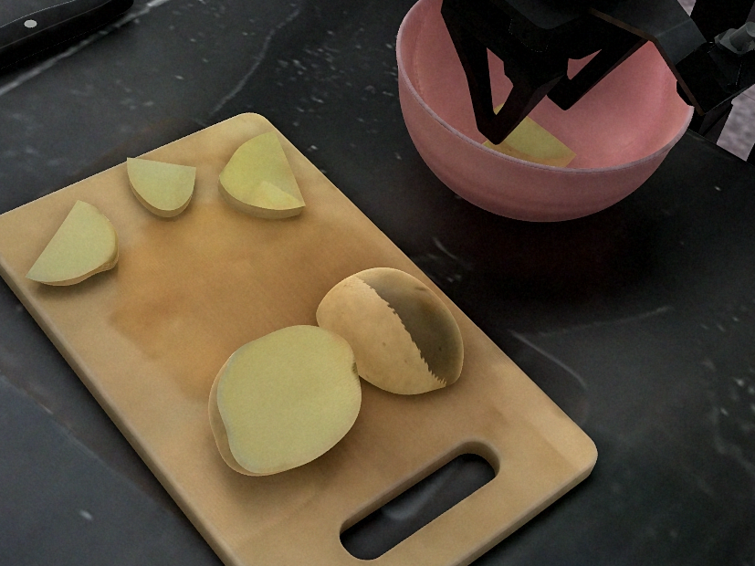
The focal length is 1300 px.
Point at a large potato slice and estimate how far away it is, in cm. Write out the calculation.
Location: (240, 185)
Opposite edges: (222, 198), (291, 169)
Size in the image = √((291 − 222)² + (198 − 169)²) = 75 px
Real size ≈ 3.8 cm
Distance = focal length × real size / size in the image = 1300 × 3.8 / 75 = 65.9 cm
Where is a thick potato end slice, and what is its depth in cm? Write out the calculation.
Location: (89, 233)
Opposite edges: (52, 237), (102, 271)
Size in the image = √((102 − 52)² + (271 − 237)²) = 60 px
Real size ≈ 2.8 cm
Distance = focal length × real size / size in the image = 1300 × 2.8 / 60 = 60.7 cm
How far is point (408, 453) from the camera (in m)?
0.55
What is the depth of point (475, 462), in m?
0.56
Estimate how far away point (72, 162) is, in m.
0.65
